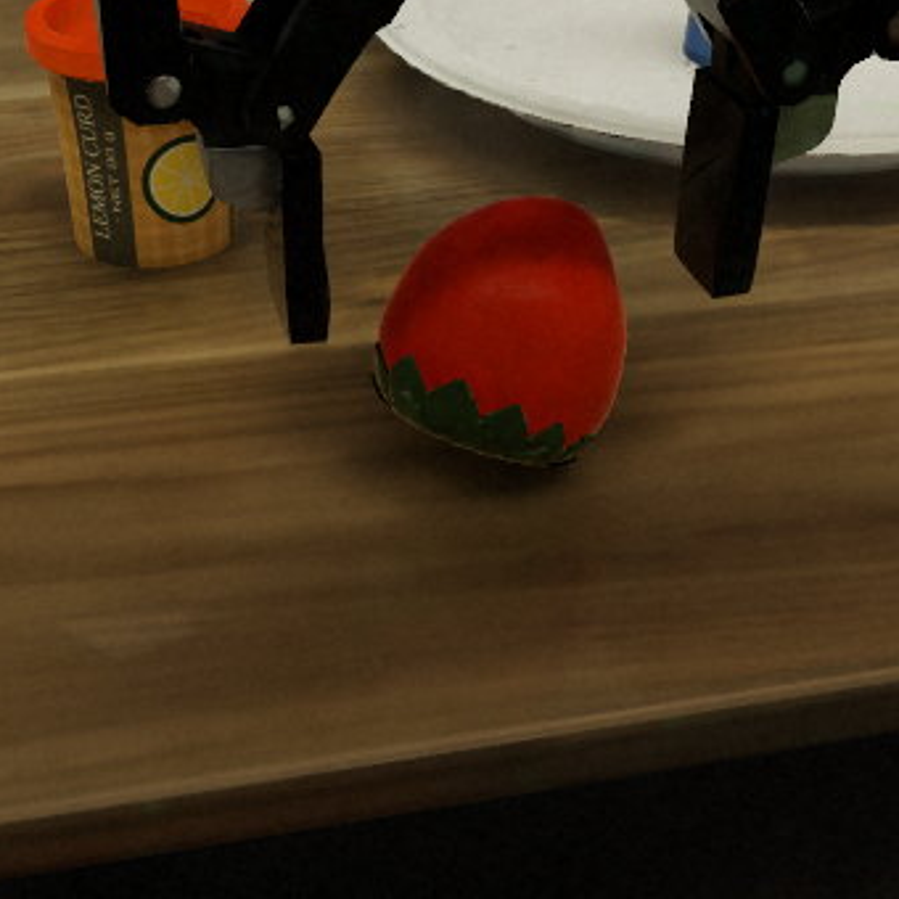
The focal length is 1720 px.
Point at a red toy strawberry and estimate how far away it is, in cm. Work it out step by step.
Position in the image: (535, 379)
Endpoints: (474, 452), (538, 196)
Apparent size = sqrt((538 - 474)^2 + (452 - 196)^2) = 264 px
Physical size: about 4.8 cm
Distance = focal length * physical size / apparent size = 1720 * 4.8 / 264 = 31.3 cm
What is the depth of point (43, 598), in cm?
29.7
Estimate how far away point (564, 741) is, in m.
0.27
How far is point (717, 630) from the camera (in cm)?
28.8
